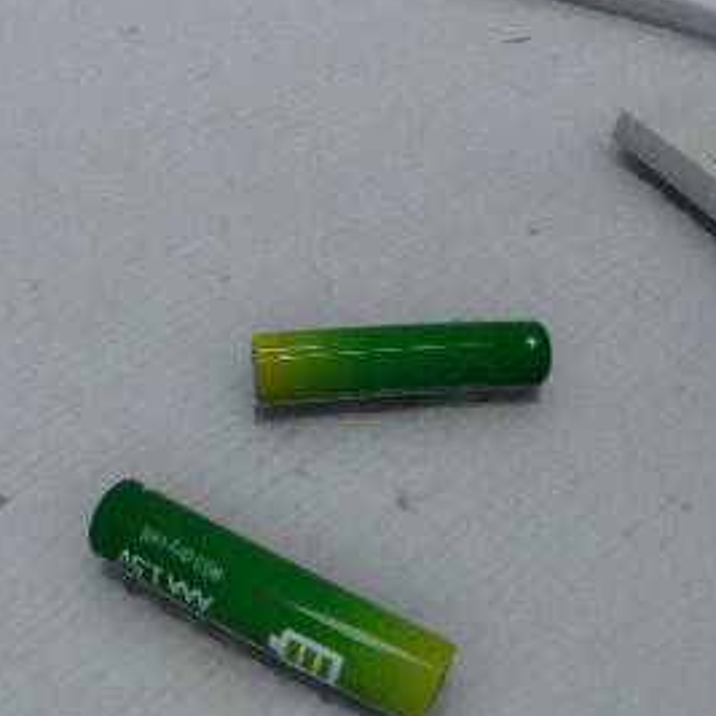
Is the spot at pixel (561, 130) in excess of 100 millimeters from the lens? Return a boolean.
Answer: True
Is the green battery @ (178, 559) in excess of 200 millimeters from the lens? Return a boolean.
Answer: False
Is the spot at pixel (510, 333) in excess of 200 millimeters from the lens? Return a boolean.
Answer: False
Is the spot at pixel (564, 183) in excess of 80 millimeters from the lens? Return a boolean.
Answer: True
Is the spot at pixel (430, 210) in excess of 93 millimeters from the lens? Return a boolean.
Answer: True
Is the spot at pixel (315, 30) in excess of 500 millimeters from the lens? Return a boolean.
Answer: False
